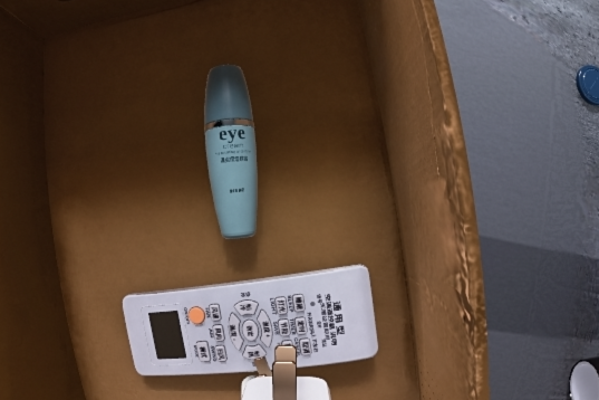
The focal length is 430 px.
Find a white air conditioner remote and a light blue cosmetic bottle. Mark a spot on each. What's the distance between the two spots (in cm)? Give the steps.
White air conditioner remote: pixel (190, 346), depth ≈ 21.1 cm
Light blue cosmetic bottle: pixel (237, 184), depth ≈ 20.4 cm
Gap across the image ≈ 8.8 cm
Depth gap = 21.1 - 20.4 = 0.7 cm
Distance = √(gap across the image² + depth gap²) = √(8.8² + 0.7²) = 8.8 cm
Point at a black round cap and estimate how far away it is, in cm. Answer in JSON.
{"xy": [592, 379], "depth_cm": 22.3}
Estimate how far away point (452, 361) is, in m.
0.14
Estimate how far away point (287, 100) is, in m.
0.23
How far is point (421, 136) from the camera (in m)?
0.15
